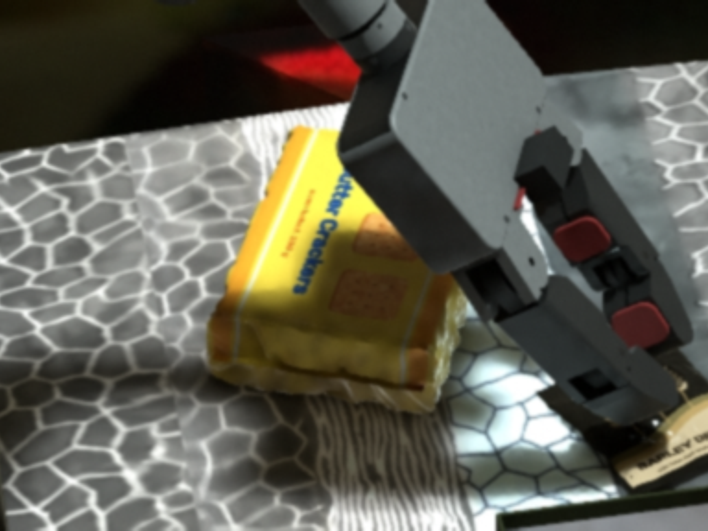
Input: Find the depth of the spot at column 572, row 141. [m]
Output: ~2.36 m
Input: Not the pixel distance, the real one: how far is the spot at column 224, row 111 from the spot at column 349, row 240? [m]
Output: ~0.82 m
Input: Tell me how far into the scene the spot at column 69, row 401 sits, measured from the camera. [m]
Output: ~2.44 m
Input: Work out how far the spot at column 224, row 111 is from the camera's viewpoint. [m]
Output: ~3.27 m
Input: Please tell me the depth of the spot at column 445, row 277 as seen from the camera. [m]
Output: ~2.43 m
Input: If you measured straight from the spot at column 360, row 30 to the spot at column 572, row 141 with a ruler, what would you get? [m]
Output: ~0.18 m
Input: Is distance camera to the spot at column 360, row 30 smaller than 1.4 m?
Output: No
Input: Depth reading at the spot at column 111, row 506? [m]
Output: ~2.36 m
